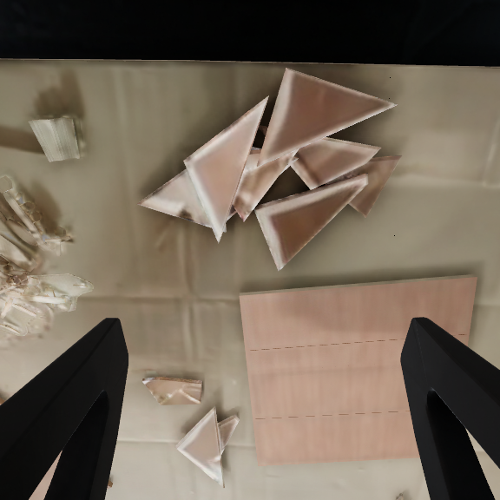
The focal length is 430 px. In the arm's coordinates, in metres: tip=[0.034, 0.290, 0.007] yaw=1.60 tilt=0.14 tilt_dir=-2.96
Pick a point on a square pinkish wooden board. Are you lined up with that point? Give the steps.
Square pinkish wooden board: pixel (286, 324)
Going straight down, the gripper lands at: (262, 184)
Offset right in the image ≈ 0.014 m
Offset up in the image ≈ -0.081 m
Image right, in the arm's axes = (cos(yaw), sin(yaw)) = (cos(1.60), sin(1.60)) = (-0.029, 1.000)
Image up, in the arm's axes = (-sin(yaw), cos(yaw)) = (-1.000, -0.029)
Move = offset right × image right + offset up × image up = 0.014 × (-0.029, 1.000) + (-0.081) × (-1.000, -0.029) = (0.081, 0.016) m
New position = tip + move = (0.034, 0.290) + (0.081, 0.016) = (0.115, 0.306) m
Distance to move = √(0.081² + 0.016²) = 0.083 m
Lined up (within 0.02 m)? 0.083 ≥ 0.02, so no
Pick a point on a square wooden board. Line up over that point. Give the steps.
Square wooden board: pixel (279, 444)
Going straight down, the gripper lands at: (262, 184)
Offset right in the image ≈ 0.013 m
Offset up in the image ≈ -0.178 m
Image right, in the arm's axes = (cos(yaw), sin(yaw)) = (cos(1.60), sin(1.60)) = (-0.029, 1.000)
Image up, in the arm's axes = (-sin(yaw), cos(yaw)) = (-1.000, -0.029)
Move = offset right × image right + offset up × image up = 0.013 × (-0.029, 1.000) + (-0.178) × (-1.000, -0.029) = (0.178, 0.018) m
New position = tip + move = (0.034, 0.290) + (0.178, 0.018) = (0.212, 0.308) m
Distance to move = √(0.178² + 0.018²) = 0.179 m
Lined up already (within 0.02 m)? 0.179 ≥ 0.02, so no
